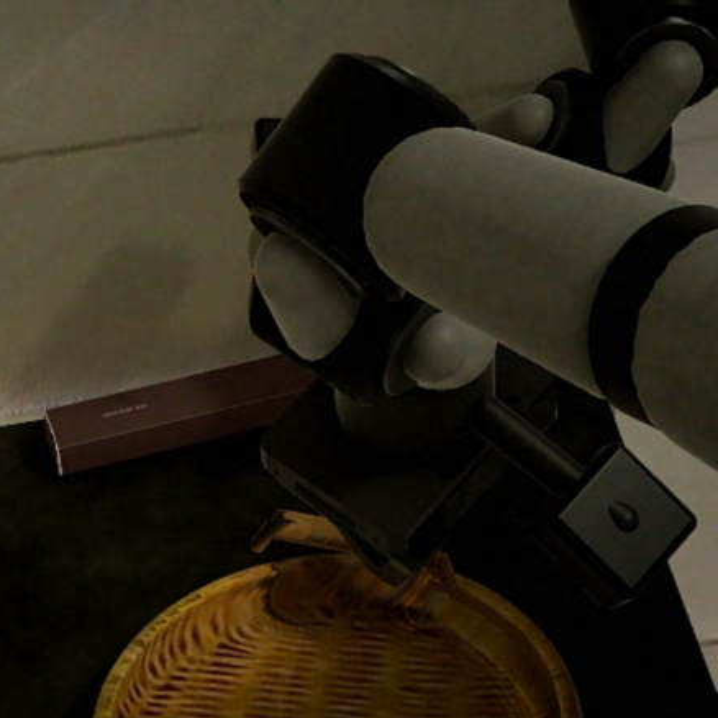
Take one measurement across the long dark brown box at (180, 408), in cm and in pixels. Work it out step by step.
Actual size ≈ 3.5 cm
Edge pixels: (174, 378), (189, 444)
Size in the image = √((189 − 174)² + (444 − 378)²) = 68 px
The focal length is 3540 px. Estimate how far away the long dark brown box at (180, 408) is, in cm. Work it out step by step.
Distance = focal length × actual size ÷ size in the image = 3540 × 3.5 ÷ 68 = 182.2 cm
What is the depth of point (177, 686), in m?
1.61
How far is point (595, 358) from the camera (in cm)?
98.7
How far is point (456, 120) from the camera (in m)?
1.10
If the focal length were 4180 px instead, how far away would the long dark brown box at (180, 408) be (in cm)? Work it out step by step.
Distance = focal length × actual size ÷ size in the image = 4180 × 3.5 ÷ 68 = 215.1 cm
